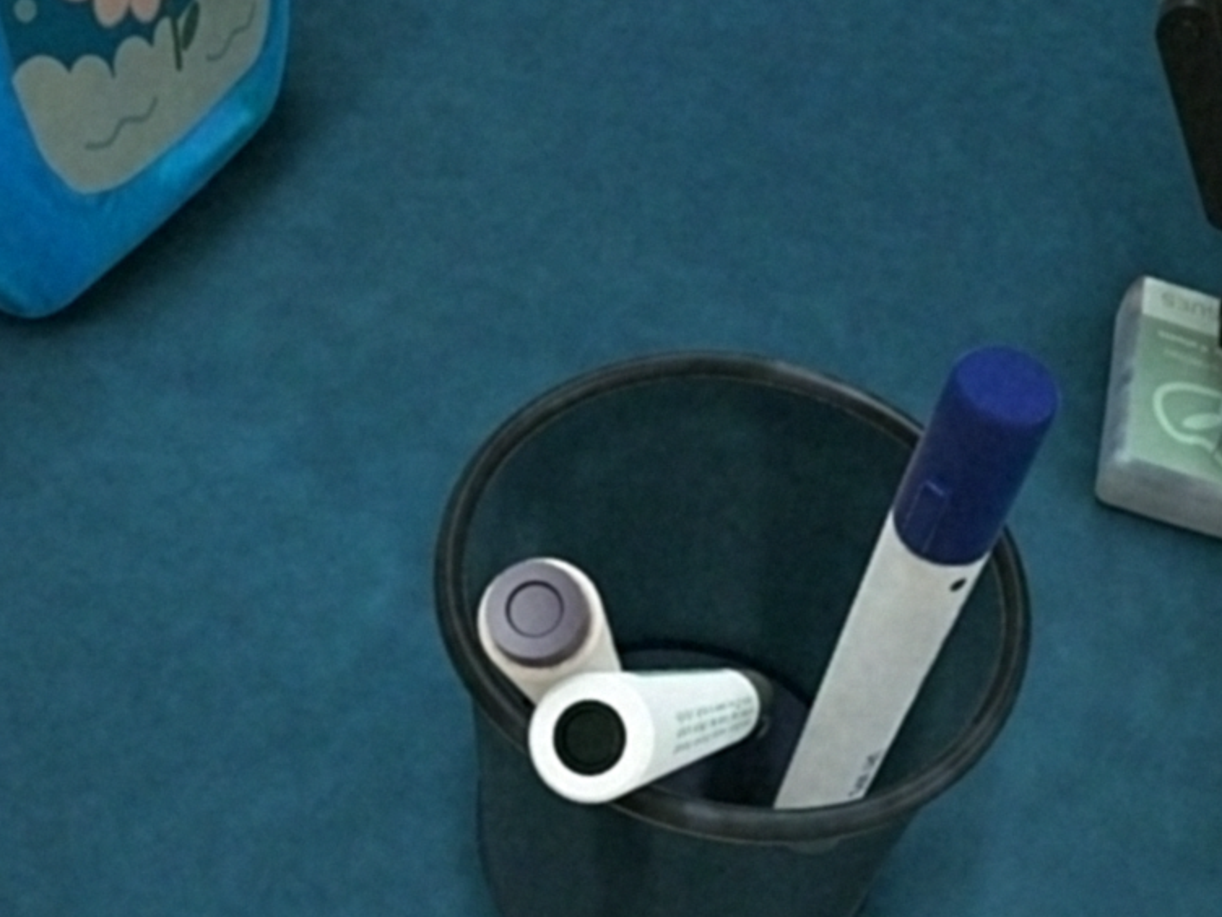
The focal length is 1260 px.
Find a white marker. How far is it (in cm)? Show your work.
Position in the image: (878, 665)
Edge pixels: (832, 658), (914, 694)
Span in pixels = sqrt((914 - 832)^2 + (694 - 658)^2) = 90 px
True span ≈ 1.5 cm
Depth = focal length * true span / span in pixels = 1260 * 1.5 / 90 = 21.0 cm
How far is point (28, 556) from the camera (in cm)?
28.5
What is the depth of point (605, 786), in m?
0.137
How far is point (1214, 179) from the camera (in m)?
0.290
